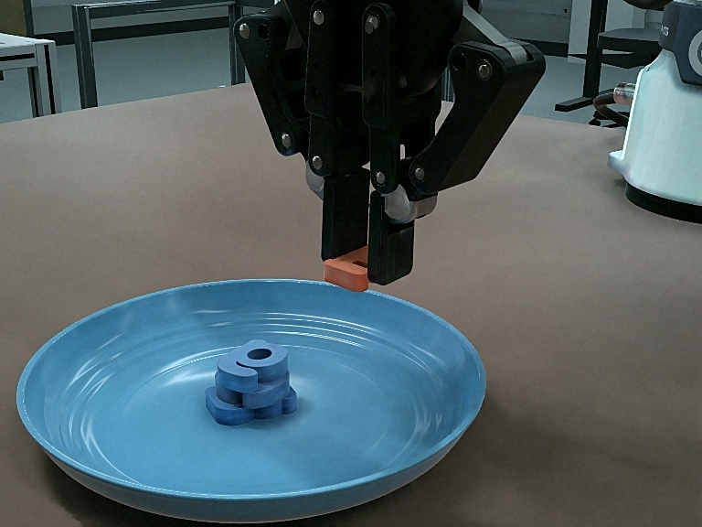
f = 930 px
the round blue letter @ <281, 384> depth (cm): 40
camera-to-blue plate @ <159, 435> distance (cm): 39
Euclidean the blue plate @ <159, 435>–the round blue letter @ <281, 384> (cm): 6
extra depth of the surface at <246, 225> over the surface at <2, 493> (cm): 31
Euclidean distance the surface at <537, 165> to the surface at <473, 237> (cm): 22
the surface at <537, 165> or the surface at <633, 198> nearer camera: surface at <633, 198>
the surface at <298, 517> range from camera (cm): 33
